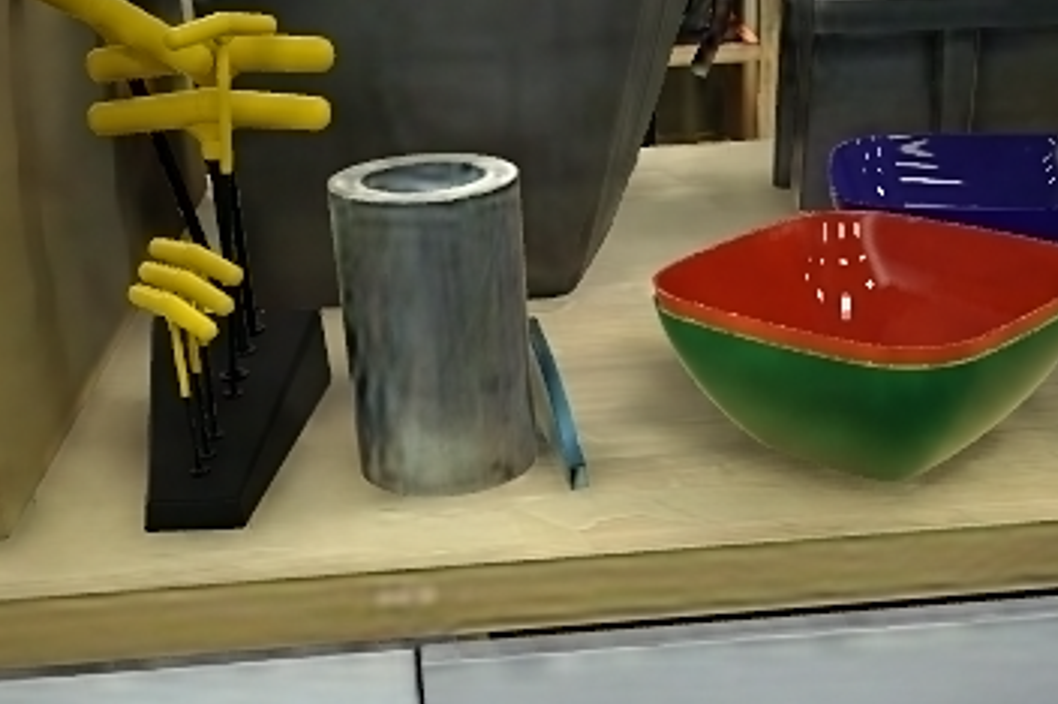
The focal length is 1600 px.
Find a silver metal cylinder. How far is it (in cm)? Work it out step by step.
Position in the image: (428, 431)
Endpoints: (421, 154), (444, 496)
Size in pixels = sqrt((444 - 421)**2 + (496 - 154)**2) = 343 px
True size ~ 17.9 cm
Distance from the camera = focal length * true size / size in pixels = 1600 * 17.9 / 343 = 83.5 cm
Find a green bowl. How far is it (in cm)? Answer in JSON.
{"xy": [900, 434], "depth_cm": 76.7}
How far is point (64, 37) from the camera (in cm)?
97.2
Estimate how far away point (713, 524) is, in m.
0.783
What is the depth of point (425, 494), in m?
0.826
